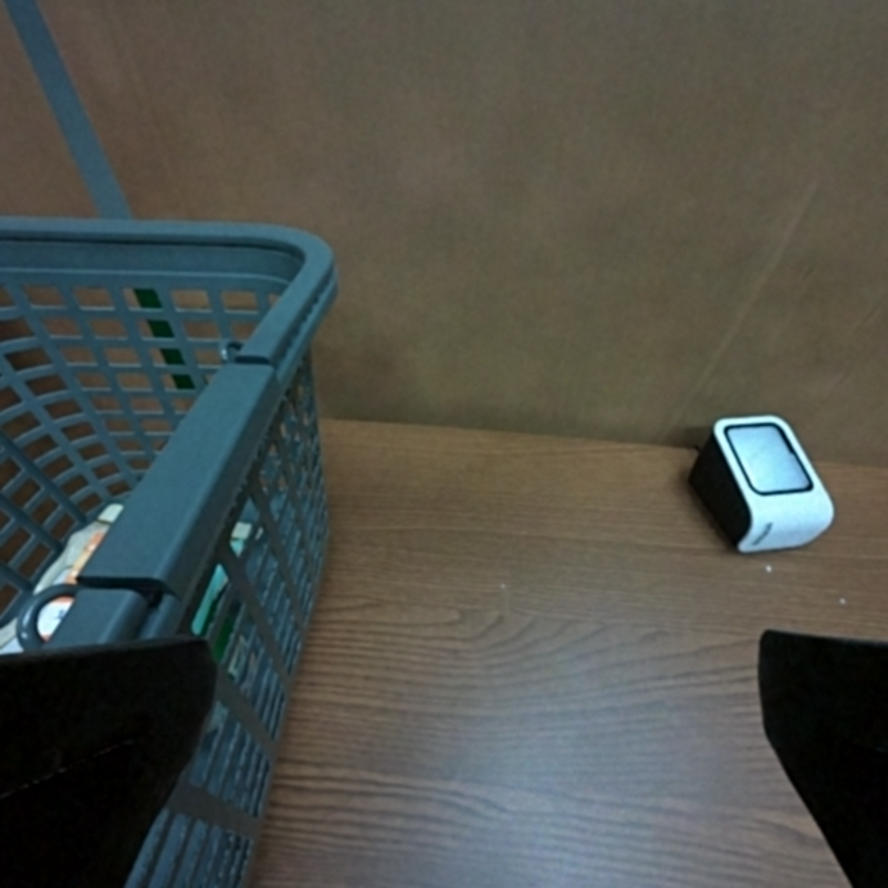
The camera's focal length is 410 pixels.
(1) How far apart are the jaw tips and the spot at (340,833)? Use centimeters.
Solution: 30.5 cm
(2) How far above or below the gripper's pointing line does the grey plastic basket at (189,509) sit in the in-hand camera? Use centimeters.
Solution: 1.9 cm up
(3) Which side of the fingers is the grey plastic basket at (189,509) on, and how far over? Use centimeters.
Solution: 7.2 cm to the left
(4) how far ahead of the gripper tips is the grey plastic basket at (189,509) along its axis
Use centimeters.
Solution: 4.9 cm
(5) Exercise: find the lateral displacement from the fingertips to the spot at (169,801). Use centimeters.
Solution: 9.6 cm to the left
(6) To aim at the spot at (169,801), must I shift up or down in what my camera sees?
Solution: down
